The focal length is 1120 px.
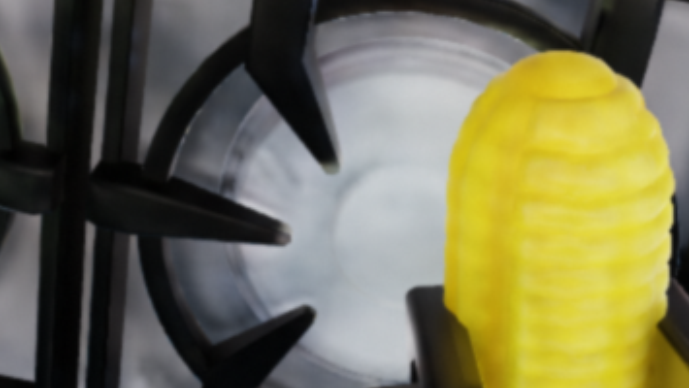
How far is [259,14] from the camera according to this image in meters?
0.213

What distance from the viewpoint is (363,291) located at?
249mm

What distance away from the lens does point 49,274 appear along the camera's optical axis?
0.252m

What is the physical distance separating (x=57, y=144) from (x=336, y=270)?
2.58 inches

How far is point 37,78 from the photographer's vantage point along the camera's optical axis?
0.248 metres

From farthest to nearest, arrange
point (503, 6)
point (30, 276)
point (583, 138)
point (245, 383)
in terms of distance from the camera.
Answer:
point (30, 276)
point (245, 383)
point (503, 6)
point (583, 138)

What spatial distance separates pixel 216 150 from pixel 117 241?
30mm

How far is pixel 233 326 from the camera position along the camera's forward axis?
26.6cm

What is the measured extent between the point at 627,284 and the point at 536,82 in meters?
0.028

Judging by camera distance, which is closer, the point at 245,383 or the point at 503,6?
the point at 503,6

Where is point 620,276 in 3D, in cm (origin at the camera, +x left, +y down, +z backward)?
(-3.5, 1.0, -13.8)

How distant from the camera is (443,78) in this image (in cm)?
23.0

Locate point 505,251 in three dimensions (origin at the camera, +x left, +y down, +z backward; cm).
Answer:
(-2.0, 0.7, -14.0)

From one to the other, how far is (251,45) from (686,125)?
0.092 m

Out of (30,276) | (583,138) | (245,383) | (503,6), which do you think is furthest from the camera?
(30,276)

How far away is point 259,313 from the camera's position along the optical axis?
26.2 centimetres

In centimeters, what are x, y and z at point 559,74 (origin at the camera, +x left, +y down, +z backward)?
(-2.7, -1.5, -13.8)

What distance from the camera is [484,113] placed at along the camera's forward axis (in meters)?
0.142

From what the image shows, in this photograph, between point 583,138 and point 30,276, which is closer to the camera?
point 583,138

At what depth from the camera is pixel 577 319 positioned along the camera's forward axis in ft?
0.457

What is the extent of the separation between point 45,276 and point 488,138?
5.66 inches

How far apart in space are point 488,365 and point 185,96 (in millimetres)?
104
